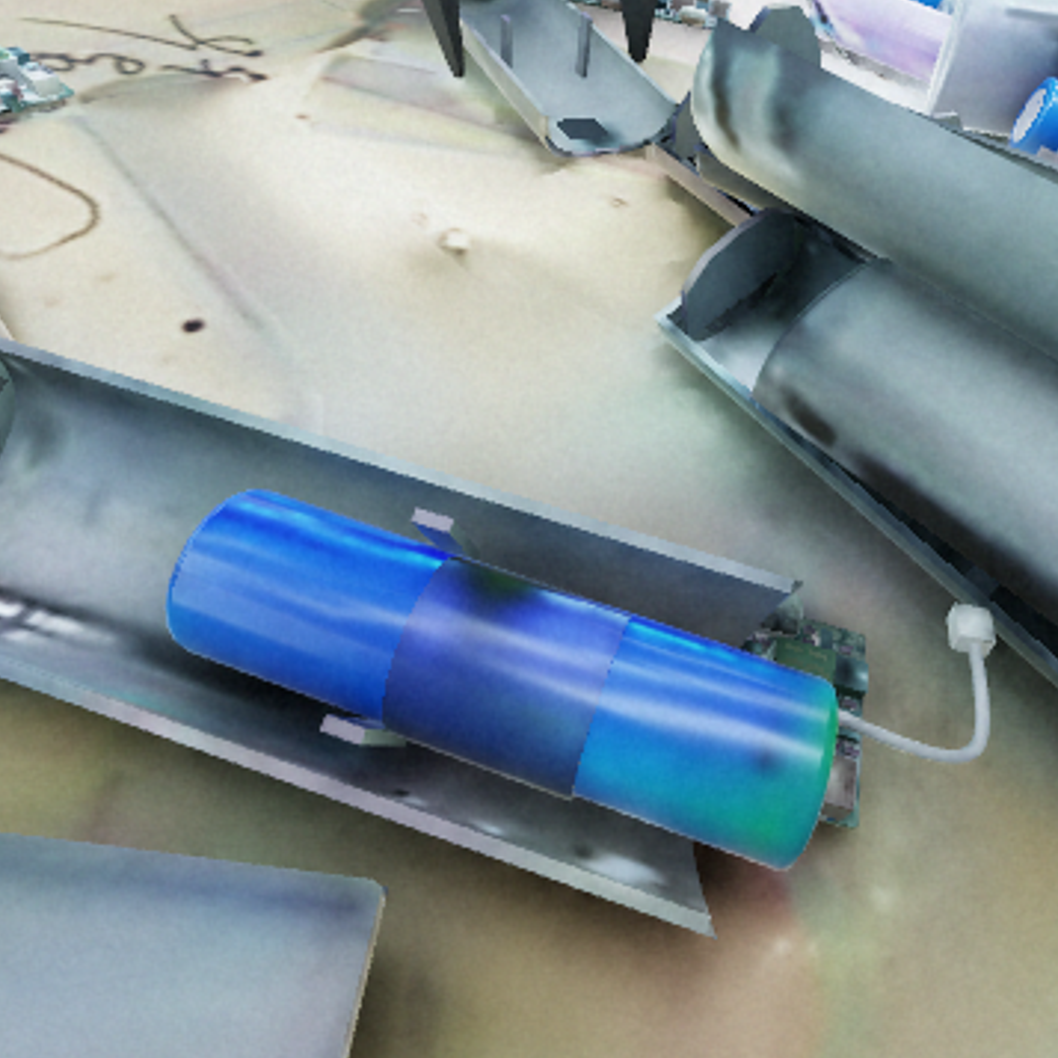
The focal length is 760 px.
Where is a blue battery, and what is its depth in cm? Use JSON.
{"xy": [499, 632], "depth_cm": 6.9}
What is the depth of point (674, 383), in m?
0.132
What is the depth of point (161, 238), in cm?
13.7
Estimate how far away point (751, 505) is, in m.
0.117
